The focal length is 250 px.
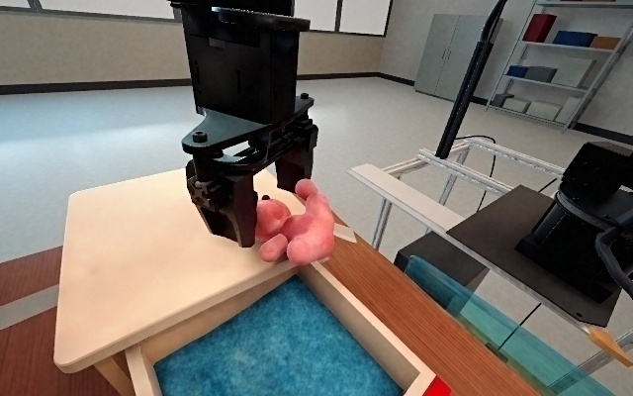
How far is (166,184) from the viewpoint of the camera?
0.717 feet

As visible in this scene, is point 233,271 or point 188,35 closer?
point 188,35

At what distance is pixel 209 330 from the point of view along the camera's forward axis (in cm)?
16.2

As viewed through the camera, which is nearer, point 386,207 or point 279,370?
point 279,370

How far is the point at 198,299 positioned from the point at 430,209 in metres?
0.35

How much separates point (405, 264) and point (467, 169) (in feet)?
0.91

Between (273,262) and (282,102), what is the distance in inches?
3.68

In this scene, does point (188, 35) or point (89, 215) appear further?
point (89, 215)

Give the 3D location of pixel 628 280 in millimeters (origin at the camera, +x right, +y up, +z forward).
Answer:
(264, -70, 216)

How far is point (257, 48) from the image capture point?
10.3 cm

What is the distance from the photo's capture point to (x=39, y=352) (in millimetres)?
197

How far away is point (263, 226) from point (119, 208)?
0.404 feet

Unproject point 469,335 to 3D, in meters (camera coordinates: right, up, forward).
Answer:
(0.142, -0.127, 0.236)

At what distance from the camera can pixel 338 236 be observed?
33.1 cm

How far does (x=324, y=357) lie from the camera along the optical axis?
0.15 metres

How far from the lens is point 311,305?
17.9 centimetres

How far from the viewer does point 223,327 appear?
0.17m
